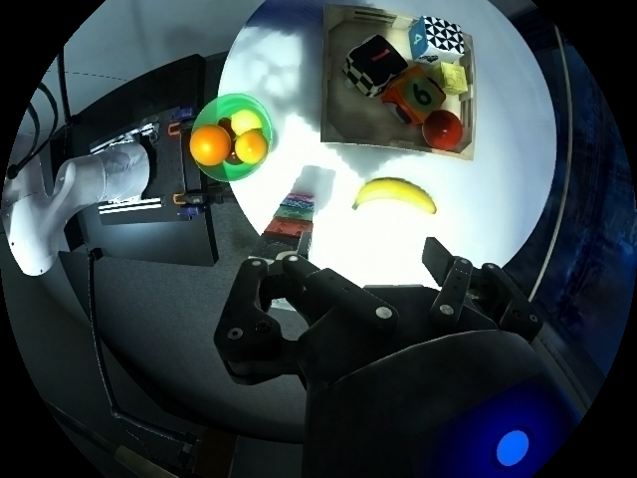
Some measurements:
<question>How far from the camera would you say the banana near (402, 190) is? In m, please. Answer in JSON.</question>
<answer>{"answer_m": 0.382}</answer>
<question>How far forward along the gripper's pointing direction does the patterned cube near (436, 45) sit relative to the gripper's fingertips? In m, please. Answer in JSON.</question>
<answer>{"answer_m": 0.199}</answer>
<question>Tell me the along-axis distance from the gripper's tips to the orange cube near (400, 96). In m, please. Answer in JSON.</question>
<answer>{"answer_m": 0.202}</answer>
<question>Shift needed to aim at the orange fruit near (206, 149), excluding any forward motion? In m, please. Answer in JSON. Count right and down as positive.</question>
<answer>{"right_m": -0.217, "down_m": -0.074}</answer>
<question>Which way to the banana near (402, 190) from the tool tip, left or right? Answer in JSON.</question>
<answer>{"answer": "right"}</answer>
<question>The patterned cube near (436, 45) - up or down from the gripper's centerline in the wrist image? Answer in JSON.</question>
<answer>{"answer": "up"}</answer>
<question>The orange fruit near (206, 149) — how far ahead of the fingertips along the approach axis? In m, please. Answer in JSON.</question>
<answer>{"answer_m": 0.159}</answer>
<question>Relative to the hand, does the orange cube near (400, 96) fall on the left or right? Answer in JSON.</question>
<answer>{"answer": "right"}</answer>
